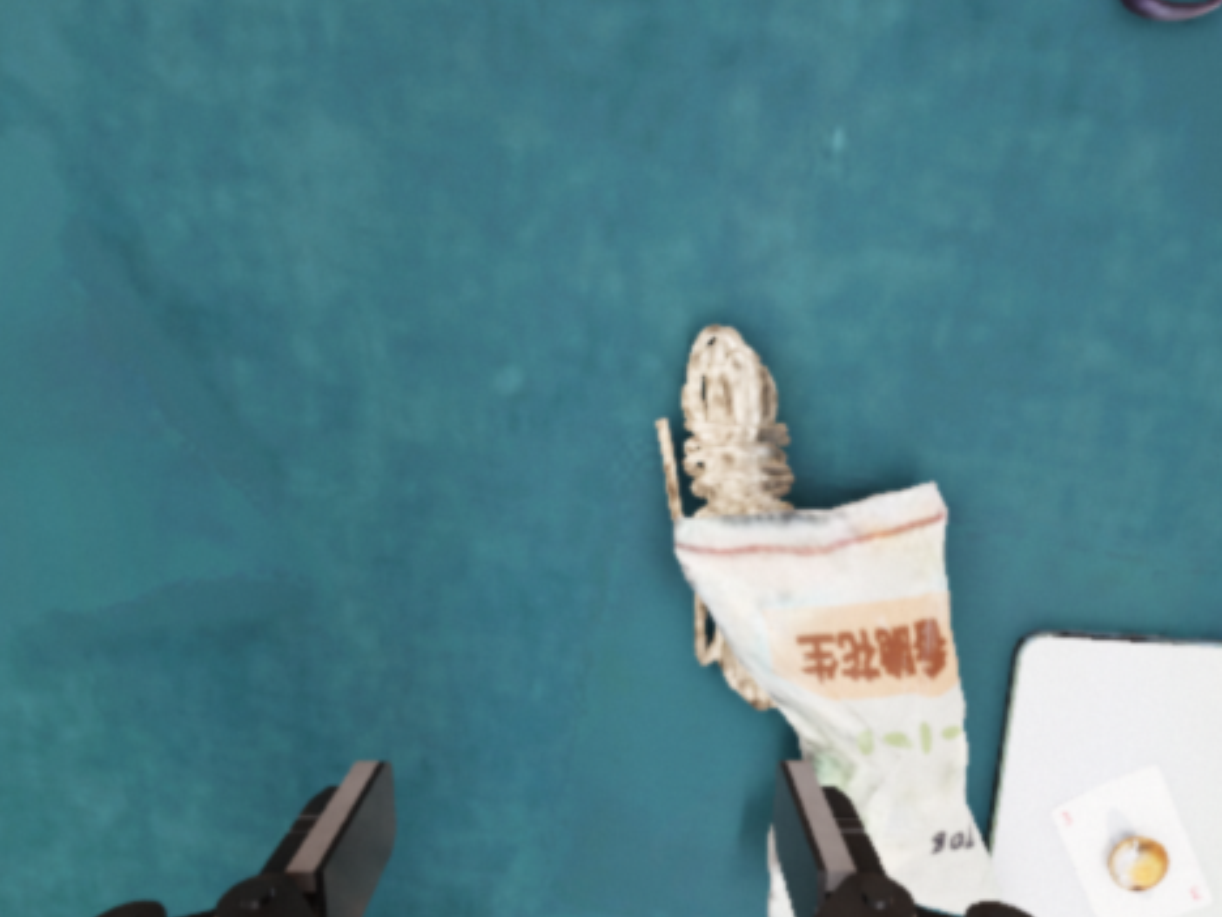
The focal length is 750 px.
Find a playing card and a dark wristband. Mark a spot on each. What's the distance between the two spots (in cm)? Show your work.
Playing card: at (1092, 837), depth ~ 37.9 cm
Dark wristband: at (1139, 1), depth ~ 30.8 cm
Difference across the image ~ 38.0 cm
Depth difference = 37.9 - 30.8 = 7.1 cm
Distance = sqrt(difference across the image**2 + depth difference**2) = sqrt(38.0**2 + 7.1**2) = 38.7 cm
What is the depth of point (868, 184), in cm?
32.8
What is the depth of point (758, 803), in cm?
38.1
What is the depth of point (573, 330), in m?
0.339
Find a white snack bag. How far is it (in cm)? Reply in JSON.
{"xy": [763, 578], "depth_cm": 31.0}
